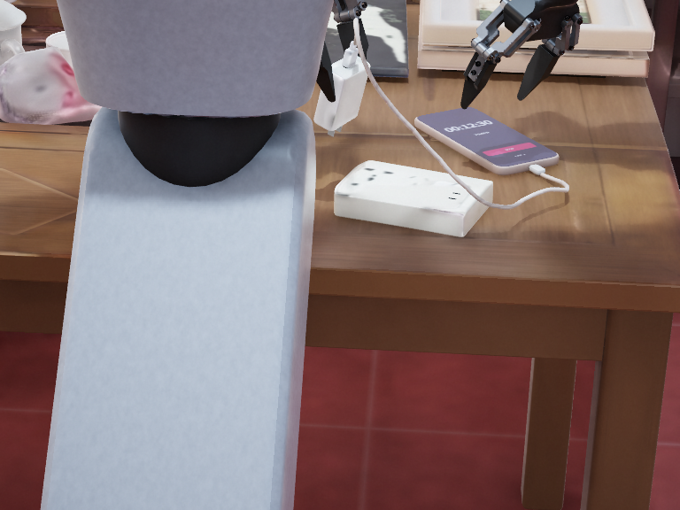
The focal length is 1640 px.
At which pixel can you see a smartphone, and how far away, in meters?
(474,127), 1.680 meters

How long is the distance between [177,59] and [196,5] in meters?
0.044

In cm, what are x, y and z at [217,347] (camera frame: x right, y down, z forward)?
(-8.8, 6.6, 117.4)

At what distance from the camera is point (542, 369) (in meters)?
2.226

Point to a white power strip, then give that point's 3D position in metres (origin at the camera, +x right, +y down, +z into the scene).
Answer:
(423, 195), at (0.076, -0.054, 1.484)

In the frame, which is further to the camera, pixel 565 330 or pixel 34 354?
pixel 34 354

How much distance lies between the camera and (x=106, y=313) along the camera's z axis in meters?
1.185

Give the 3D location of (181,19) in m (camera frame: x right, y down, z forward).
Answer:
(-0.110, -0.163, 1.140)

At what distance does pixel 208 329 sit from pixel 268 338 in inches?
1.73

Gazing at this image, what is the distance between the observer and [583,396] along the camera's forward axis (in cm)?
262.0

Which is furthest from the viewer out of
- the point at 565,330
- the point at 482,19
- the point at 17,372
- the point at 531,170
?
the point at 17,372

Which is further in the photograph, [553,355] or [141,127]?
[553,355]

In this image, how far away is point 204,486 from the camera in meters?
1.140

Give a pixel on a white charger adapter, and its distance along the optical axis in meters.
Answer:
(328, 115), 1.466 meters

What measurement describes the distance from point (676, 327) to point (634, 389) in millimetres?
1427

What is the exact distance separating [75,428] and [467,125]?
2.185ft

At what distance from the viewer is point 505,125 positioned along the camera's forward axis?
168.7cm

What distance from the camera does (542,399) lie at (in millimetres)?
2246

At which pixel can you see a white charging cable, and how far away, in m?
(355, 25), 1.391 m

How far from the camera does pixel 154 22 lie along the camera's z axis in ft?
3.749

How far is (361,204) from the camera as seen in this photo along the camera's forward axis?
1477 mm
